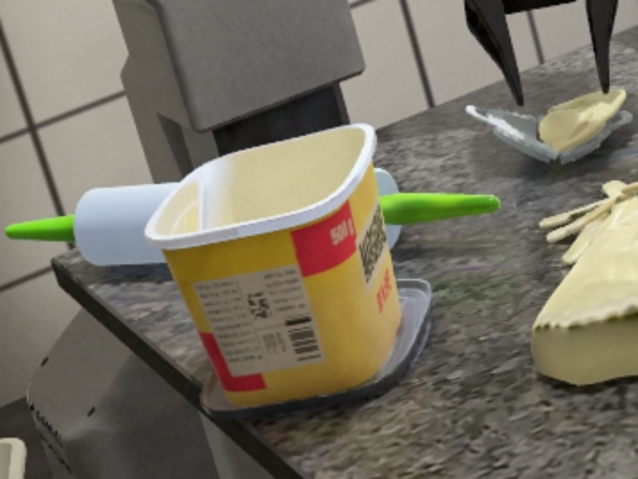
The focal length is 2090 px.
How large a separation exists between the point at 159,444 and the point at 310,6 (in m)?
0.470

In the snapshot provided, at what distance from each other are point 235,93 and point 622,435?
92.2cm

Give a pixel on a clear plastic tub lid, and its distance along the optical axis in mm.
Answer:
(413,292), 1104 mm

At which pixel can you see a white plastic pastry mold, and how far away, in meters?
(513, 133), 1.237 meters

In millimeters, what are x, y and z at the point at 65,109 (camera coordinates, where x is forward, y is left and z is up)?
(3082, 374, 191)

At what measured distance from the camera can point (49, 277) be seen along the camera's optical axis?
3.122 metres

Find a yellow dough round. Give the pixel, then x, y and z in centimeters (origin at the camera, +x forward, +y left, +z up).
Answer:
(565,118), at (125.7, -14.9, 7.3)

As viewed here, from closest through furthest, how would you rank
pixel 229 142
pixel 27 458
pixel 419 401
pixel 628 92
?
pixel 419 401
pixel 628 92
pixel 229 142
pixel 27 458

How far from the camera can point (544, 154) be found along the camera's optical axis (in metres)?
1.238

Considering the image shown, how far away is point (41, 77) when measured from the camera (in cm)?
305.9

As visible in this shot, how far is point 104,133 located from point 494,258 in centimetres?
203.7

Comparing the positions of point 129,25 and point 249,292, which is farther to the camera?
point 129,25

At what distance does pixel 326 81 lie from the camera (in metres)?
1.792

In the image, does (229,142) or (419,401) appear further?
(229,142)

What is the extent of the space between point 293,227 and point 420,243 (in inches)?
8.67

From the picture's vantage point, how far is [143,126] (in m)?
2.099

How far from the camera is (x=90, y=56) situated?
308.2cm

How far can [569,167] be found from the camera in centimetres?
123.4

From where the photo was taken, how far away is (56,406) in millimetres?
2048

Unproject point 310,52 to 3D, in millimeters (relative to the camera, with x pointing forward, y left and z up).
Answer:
(1781, 8, 159)

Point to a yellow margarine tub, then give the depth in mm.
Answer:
(306, 301), 988 mm
